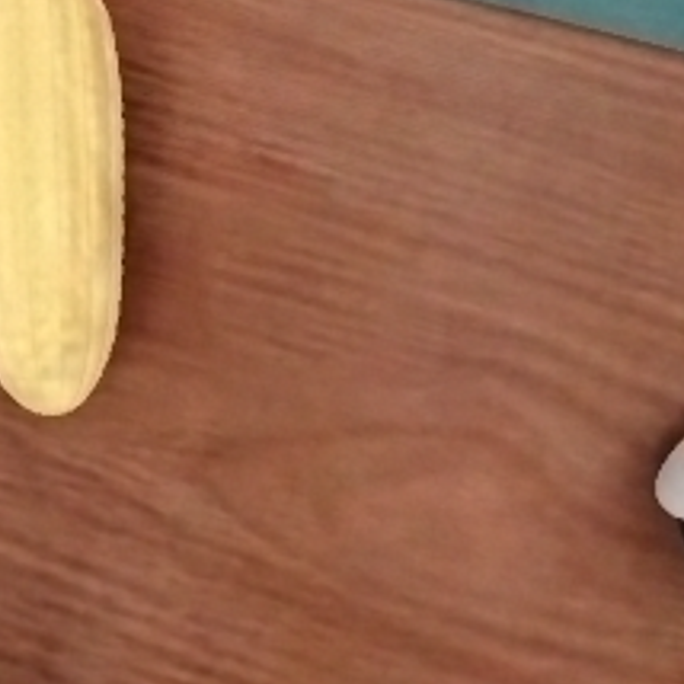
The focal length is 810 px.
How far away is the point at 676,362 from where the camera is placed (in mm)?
200

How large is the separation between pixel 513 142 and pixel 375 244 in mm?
38

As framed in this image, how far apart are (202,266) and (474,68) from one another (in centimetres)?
7.6

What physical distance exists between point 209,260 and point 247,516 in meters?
0.058

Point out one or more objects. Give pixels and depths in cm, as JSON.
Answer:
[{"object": "yellow corn", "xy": [52, 212], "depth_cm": 14.6}]

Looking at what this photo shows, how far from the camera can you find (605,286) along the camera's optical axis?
19.5 centimetres

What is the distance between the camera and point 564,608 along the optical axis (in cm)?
20.2

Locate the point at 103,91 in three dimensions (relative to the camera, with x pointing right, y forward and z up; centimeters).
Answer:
(-4.7, 15.0, 4.9)

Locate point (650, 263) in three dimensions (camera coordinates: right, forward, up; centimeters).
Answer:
(6.7, 19.6, 1.9)

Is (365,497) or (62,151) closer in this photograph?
(62,151)

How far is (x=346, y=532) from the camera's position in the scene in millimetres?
193

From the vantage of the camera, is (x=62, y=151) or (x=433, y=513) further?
(x=433, y=513)

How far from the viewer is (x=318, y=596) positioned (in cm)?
19.4

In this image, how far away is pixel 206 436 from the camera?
0.186 m

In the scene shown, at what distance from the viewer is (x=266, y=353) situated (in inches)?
7.32

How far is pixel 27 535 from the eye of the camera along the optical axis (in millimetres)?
183

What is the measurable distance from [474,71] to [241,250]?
66mm
